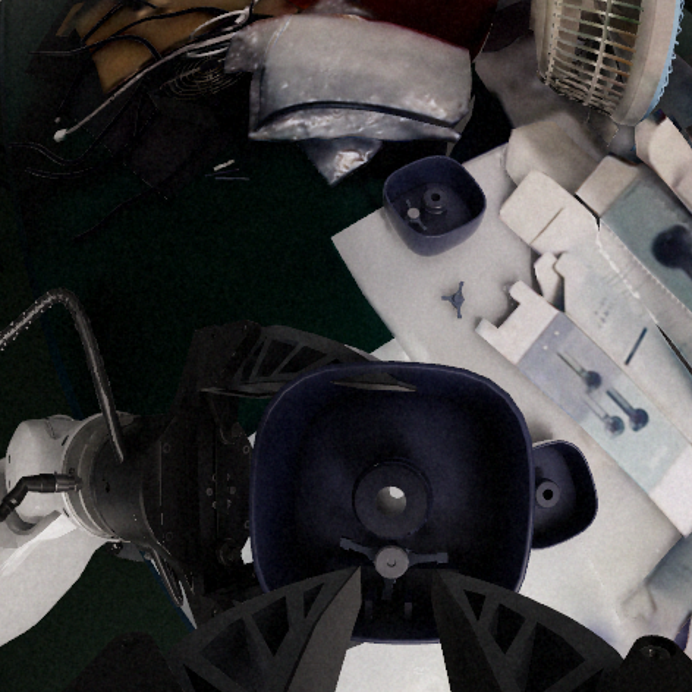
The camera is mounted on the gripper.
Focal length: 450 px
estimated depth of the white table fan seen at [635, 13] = 12.3 inches
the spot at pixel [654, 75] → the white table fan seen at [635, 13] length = 3.9 inches
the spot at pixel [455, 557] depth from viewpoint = 5.9 inches
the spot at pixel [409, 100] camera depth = 15.0 inches
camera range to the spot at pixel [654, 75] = 11.9 inches
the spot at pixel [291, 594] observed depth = 3.2 inches
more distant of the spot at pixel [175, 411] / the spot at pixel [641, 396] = the spot at pixel [641, 396]
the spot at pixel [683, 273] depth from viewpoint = 13.2 inches
